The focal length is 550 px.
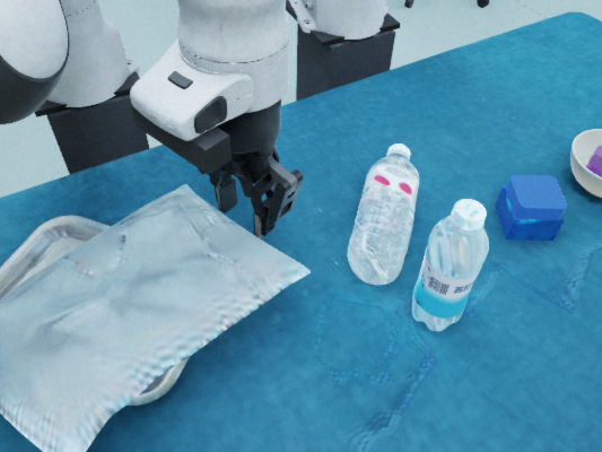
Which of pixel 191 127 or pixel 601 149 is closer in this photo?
pixel 191 127

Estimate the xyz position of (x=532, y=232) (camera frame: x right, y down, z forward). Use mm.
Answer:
(294, 8, 700)

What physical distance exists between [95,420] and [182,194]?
258mm

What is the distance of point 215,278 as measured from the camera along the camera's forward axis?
1.696ft

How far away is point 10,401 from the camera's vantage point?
0.434m

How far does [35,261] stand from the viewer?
2.188ft

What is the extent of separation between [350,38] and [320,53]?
69 millimetres

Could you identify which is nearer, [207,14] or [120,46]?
[207,14]

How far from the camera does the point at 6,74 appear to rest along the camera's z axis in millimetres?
286

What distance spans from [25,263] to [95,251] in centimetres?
17.8

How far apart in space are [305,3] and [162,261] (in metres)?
0.735

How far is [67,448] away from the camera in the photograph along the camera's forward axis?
0.405m

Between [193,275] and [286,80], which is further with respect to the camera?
[193,275]

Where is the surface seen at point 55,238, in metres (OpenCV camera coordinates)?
(-0.304, 0.016, 0.690)

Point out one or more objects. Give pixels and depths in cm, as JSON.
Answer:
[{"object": "small clear water bottle", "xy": [443, 281], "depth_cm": 54.8}, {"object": "large clear bottle", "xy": [377, 266], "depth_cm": 63.0}, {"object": "blue block", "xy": [525, 214], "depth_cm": 67.8}, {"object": "grey bag", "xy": [97, 345], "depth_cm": 45.6}]

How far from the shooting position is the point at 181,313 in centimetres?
48.9

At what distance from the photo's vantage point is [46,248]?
2.233 feet

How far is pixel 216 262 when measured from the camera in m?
0.530
